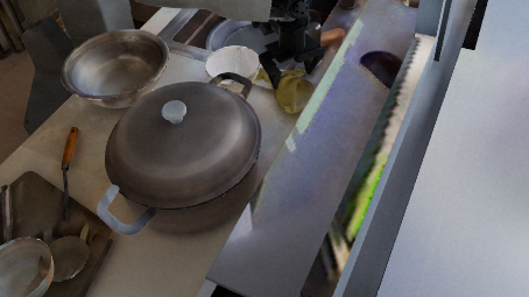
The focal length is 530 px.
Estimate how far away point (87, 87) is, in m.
1.32
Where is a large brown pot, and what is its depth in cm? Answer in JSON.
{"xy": [216, 209], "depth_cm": 98.5}
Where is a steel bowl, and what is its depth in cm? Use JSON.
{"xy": [108, 65], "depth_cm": 138.0}
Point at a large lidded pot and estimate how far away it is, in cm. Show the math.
Pixel: (174, 161)
Edge pixels: (130, 197), (235, 93)
Apparent size = √((235 − 130)² + (197 − 93)²) = 148 px
Real size ≈ 28.7 cm
Distance = focal length × real size / apparent size = 530 × 28.7 / 148 = 102.8 cm
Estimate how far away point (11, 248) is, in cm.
95.5
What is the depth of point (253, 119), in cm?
105.5
